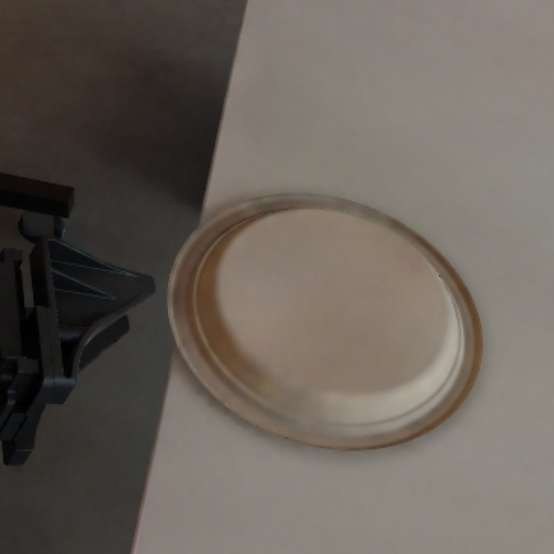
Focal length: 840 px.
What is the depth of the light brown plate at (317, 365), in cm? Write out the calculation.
True span ≈ 22.9 cm
Opposite edges: (180, 249), (469, 394)
Span in the image = √((469 − 180)² + (394 − 249)²) = 323 px
Depth = focal length × true span ÷ span in the image = 840 × 22.9 ÷ 323 = 59.6 cm
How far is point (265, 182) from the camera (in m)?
0.67
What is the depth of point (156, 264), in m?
1.54
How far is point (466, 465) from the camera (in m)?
0.56
